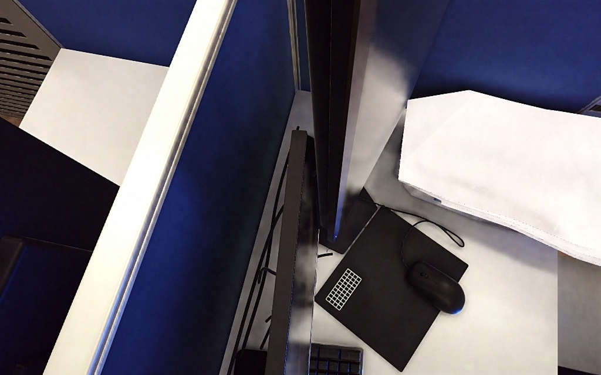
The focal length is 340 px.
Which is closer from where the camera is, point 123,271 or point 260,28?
point 123,271

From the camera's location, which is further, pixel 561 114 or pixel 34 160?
pixel 561 114

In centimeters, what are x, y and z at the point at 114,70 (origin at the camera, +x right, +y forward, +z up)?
(-47.2, 86.2, 29.9)

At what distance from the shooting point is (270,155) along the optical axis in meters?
0.69

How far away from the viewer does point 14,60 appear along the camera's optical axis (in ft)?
4.05

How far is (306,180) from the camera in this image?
26.0 cm

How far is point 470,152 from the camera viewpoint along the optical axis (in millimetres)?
636

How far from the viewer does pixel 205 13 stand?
0.33 m

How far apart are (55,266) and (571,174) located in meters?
0.84

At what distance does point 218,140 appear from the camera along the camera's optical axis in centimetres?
39.3

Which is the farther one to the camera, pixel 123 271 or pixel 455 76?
pixel 455 76

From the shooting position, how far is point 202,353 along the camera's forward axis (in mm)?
502

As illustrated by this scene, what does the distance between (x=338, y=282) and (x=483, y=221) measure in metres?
0.33

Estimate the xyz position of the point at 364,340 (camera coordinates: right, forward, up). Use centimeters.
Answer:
(12.1, 64.2, -29.1)

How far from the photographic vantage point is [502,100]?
0.66m

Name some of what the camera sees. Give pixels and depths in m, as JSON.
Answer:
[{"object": "black mouse", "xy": [448, 298], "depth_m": 0.627}, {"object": "black monitor", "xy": [293, 299], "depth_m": 0.218}]

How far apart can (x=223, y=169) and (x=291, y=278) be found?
0.833 feet

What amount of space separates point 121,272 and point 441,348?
60.0 cm
